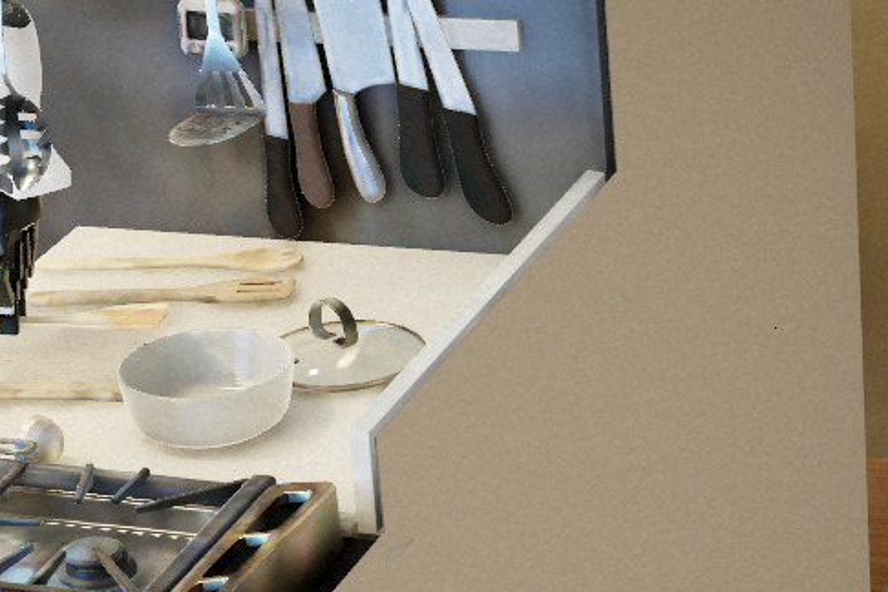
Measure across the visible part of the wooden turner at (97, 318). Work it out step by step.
Real size ≈ 15.6 cm
Edges: (20, 324), (165, 314)
Size in pixels = √((165 - 20)² + (324 - 314)²) = 145 px
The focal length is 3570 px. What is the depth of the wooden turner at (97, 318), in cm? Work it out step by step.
Depth = focal length × real size / size in pixels = 3570 × 15.6 / 145 = 384.1 cm
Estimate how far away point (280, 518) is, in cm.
328.2
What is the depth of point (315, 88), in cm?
391.3
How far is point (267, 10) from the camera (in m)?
3.895
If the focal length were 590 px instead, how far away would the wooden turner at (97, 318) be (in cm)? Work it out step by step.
Depth = focal length × real size / size in pixels = 590 × 15.6 / 145 = 63.5 cm
